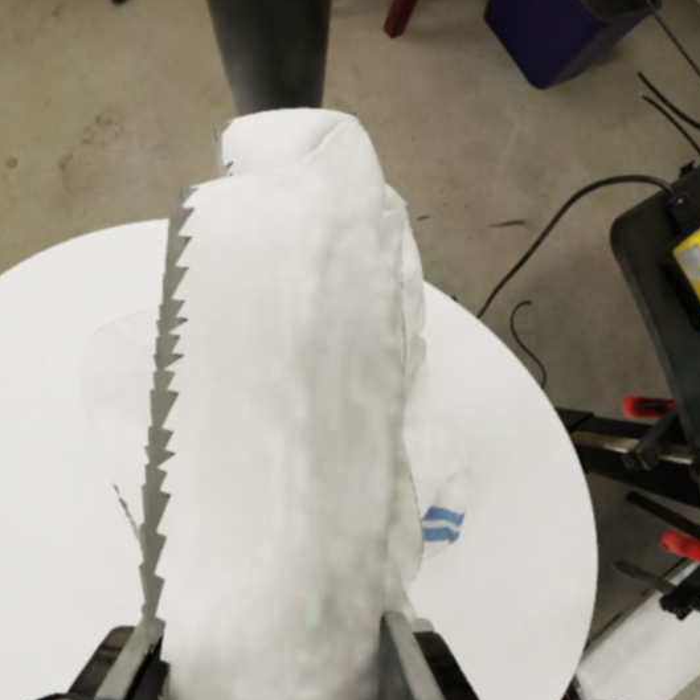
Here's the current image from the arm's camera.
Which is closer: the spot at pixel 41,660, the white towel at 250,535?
The white towel at 250,535
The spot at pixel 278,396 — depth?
2.9 inches
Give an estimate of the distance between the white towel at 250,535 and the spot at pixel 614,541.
60.3 inches
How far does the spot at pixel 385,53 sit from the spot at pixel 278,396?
55.0 inches
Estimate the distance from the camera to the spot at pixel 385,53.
47.5 inches
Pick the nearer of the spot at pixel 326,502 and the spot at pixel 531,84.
The spot at pixel 326,502
